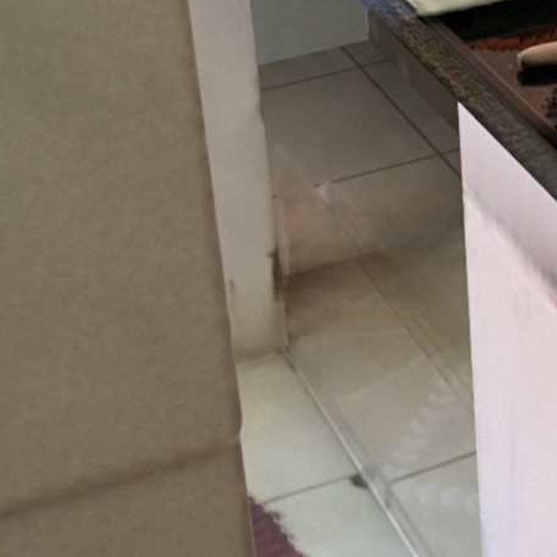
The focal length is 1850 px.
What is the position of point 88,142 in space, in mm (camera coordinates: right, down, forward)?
(-80, -58, 785)

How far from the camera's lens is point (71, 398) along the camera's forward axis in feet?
2.780

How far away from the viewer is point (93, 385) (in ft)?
2.781

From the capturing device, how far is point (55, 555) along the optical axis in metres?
0.901

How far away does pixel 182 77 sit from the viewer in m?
0.785

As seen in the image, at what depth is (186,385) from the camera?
2.839 feet

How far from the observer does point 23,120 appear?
0.770 m

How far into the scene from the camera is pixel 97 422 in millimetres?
858

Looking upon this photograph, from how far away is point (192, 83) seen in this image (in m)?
0.789

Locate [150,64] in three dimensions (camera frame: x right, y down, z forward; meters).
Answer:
(-0.054, -0.090, 0.777)

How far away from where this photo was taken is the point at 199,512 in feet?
3.013

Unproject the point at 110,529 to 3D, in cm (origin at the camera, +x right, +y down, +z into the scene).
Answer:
(-8.0, 12.0, 90.5)
